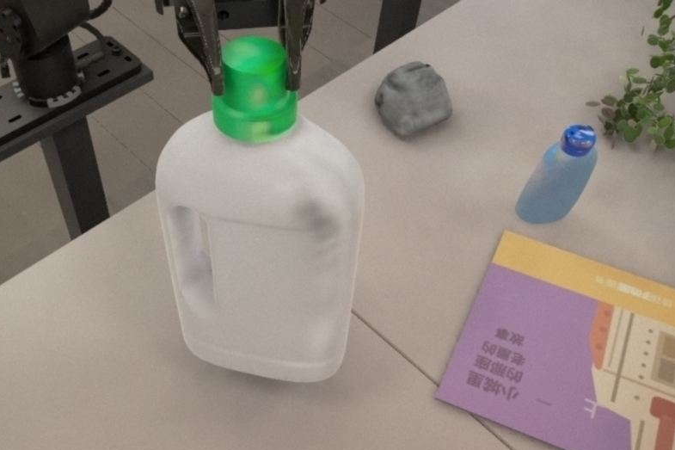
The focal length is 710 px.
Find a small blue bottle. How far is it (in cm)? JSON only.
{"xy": [561, 171], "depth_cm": 61.1}
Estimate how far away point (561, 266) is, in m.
0.638
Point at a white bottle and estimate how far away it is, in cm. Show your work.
Location: (262, 240)
Edge pixels: (165, 242), (359, 250)
Size in pixels = √((359 - 165)² + (250 - 242)²) = 194 px
True size ≈ 12.0 cm
Distance from the camera = focal length × true size / size in pixels = 710 × 12.0 / 194 = 43.9 cm
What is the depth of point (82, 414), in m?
0.553
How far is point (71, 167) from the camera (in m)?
0.828
